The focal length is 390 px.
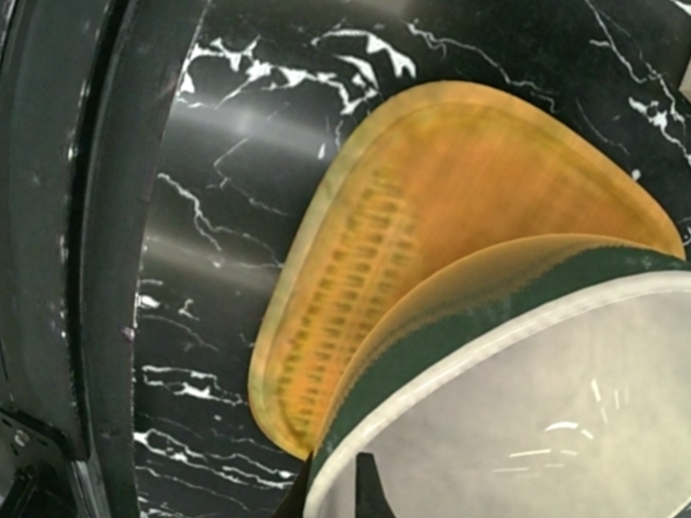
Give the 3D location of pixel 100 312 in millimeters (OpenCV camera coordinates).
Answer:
(-135, 26, 186)

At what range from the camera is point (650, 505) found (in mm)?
105

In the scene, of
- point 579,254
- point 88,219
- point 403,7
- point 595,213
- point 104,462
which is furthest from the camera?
point 104,462

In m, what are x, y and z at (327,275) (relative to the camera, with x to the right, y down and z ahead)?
(-0.007, 0.007, 0.159)

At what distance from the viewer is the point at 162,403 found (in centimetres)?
19.7

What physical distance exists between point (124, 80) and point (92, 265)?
0.304ft

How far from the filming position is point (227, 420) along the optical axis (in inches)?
7.89

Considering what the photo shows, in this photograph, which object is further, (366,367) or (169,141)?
(169,141)

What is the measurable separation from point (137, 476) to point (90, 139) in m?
0.227

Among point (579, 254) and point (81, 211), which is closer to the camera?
point (579, 254)

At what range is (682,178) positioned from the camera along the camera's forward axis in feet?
0.472

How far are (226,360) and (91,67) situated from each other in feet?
0.490

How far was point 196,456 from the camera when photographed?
214 mm

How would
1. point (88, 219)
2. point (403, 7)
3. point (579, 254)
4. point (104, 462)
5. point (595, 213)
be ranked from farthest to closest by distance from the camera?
point (104, 462) → point (88, 219) → point (595, 213) → point (403, 7) → point (579, 254)

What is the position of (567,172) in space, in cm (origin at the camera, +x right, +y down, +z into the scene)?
(8.8, -3.7, 13.9)

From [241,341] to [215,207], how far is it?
0.213 feet

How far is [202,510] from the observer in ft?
0.788

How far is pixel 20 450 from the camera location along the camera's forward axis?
20.6cm

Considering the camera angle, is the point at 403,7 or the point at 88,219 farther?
the point at 88,219

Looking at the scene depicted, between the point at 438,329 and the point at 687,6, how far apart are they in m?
0.204

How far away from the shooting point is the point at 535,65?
13.1 centimetres

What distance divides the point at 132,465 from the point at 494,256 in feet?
0.955

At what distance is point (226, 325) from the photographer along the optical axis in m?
0.176
